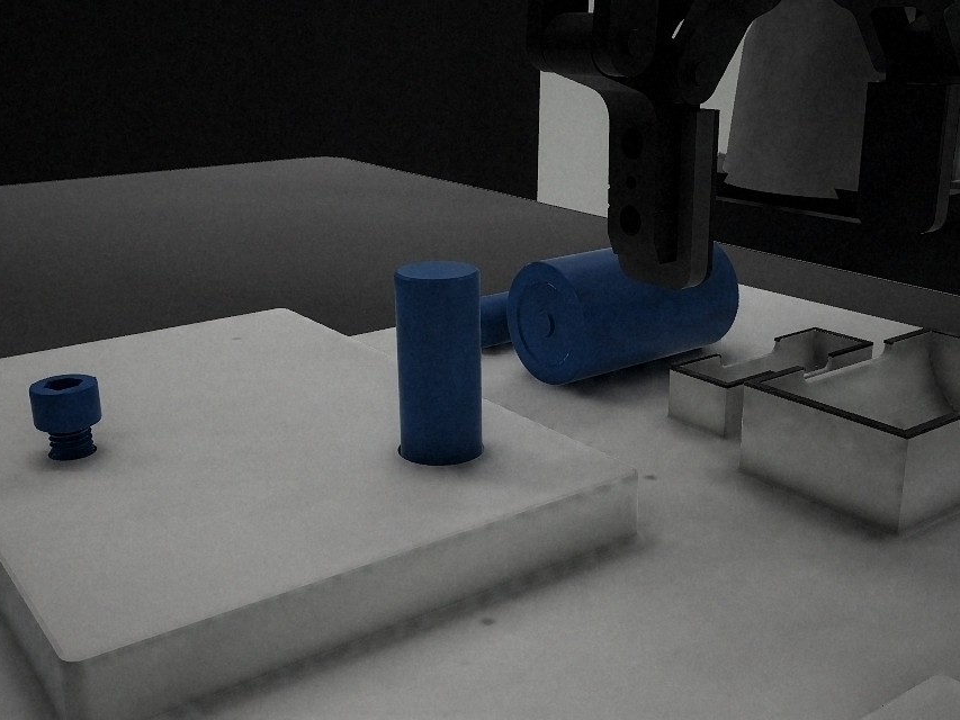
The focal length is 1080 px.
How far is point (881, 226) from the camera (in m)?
0.284
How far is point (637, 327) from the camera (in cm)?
28.2
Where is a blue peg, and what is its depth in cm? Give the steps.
Pixel: (443, 357)
Edges: (436, 261), (439, 465)
Size in pixels = √((439 − 436)² + (465 − 261)²) = 204 px
Actual size ≈ 3.9 cm
Distance = focal length × actual size / size in pixels = 1080 × 3.9 / 204 = 20.6 cm
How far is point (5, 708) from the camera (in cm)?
15.8
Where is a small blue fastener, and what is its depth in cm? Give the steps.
Pixel: (61, 405)
Edges: (61, 374), (73, 460)
Size in pixels = √((73 − 61)² + (460 − 374)²) = 87 px
Actual size ≈ 1.7 cm
Distance = focal length × actual size / size in pixels = 1080 × 1.7 / 87 = 21.1 cm
